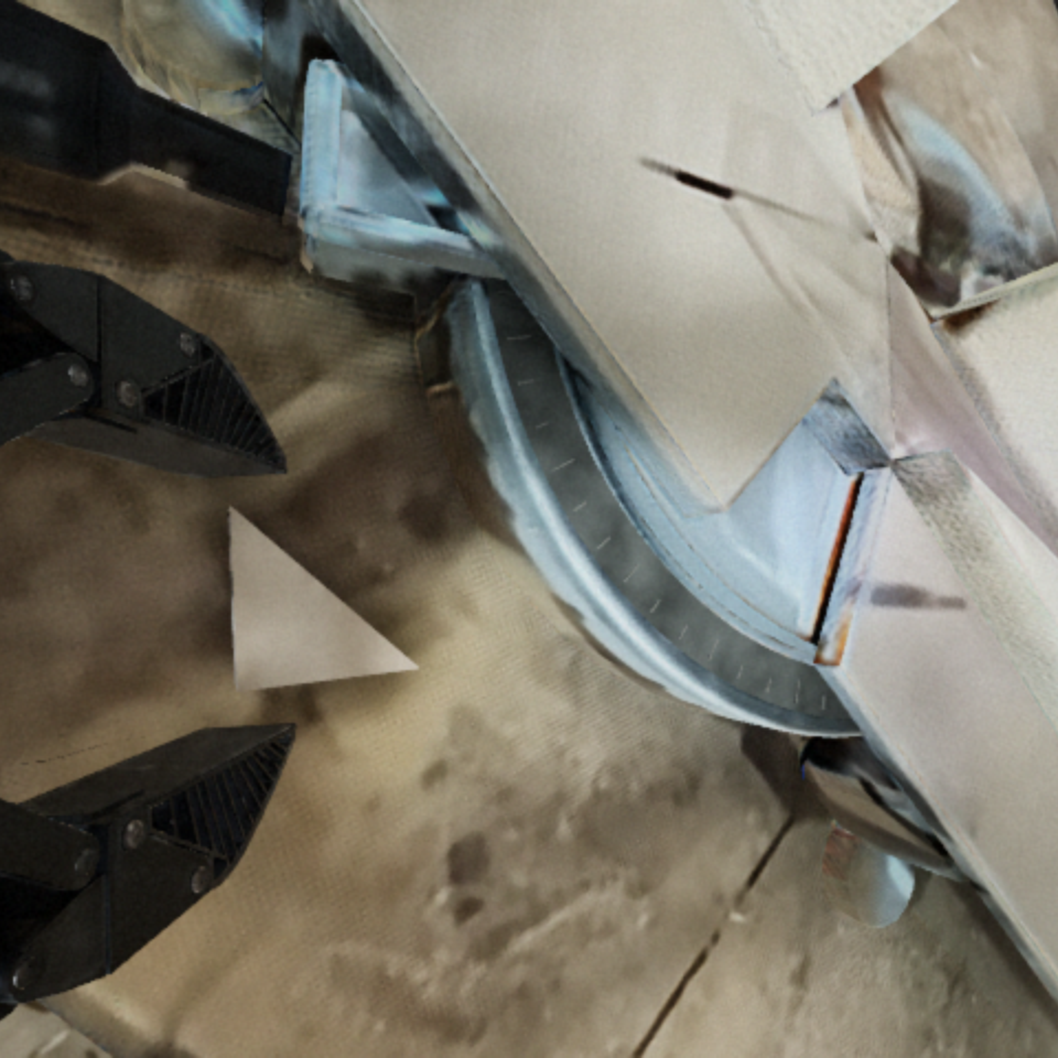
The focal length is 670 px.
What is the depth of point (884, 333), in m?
0.22
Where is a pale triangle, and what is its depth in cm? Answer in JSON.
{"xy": [274, 635], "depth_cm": 18.3}
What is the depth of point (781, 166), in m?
0.21
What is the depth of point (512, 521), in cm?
21.3
